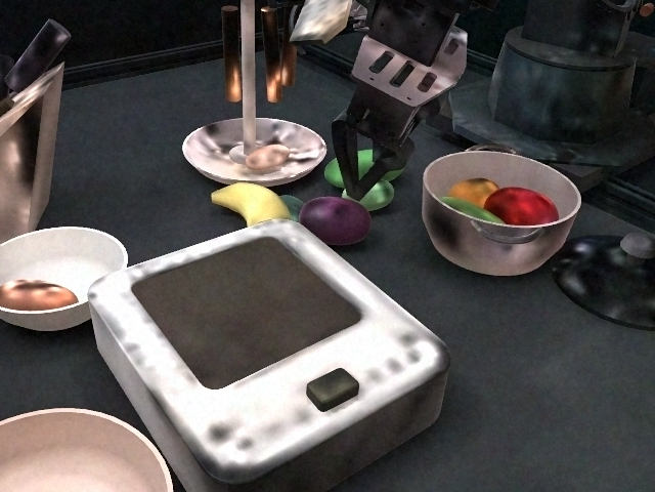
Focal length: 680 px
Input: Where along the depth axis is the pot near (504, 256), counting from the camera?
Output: The pot near (504, 256) sits 50 centimeters from the camera.
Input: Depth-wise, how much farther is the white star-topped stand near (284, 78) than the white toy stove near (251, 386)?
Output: Measured from the camera, the white star-topped stand near (284, 78) sits behind the white toy stove near (251, 386) by 28 centimeters.
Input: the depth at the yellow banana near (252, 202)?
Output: From the viewpoint of this photo, the yellow banana near (252, 202) is 54 centimeters away.
